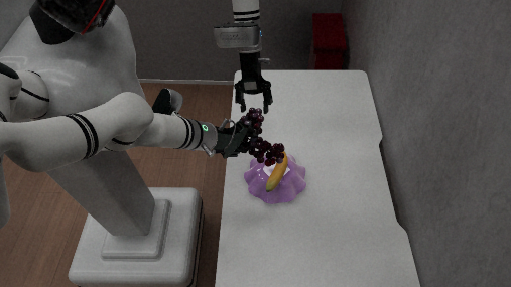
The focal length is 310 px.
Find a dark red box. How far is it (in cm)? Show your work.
Position in the image: (326, 30)
Endpoints: (311, 41), (345, 41)
Apparent size = 345 - 311 = 34 px
Real size: about 18.4 cm
Distance = focal length * real size / apparent size = 310 * 18.4 / 34 = 167.8 cm
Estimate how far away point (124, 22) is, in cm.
72.0
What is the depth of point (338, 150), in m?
1.160
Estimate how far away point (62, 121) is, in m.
0.360
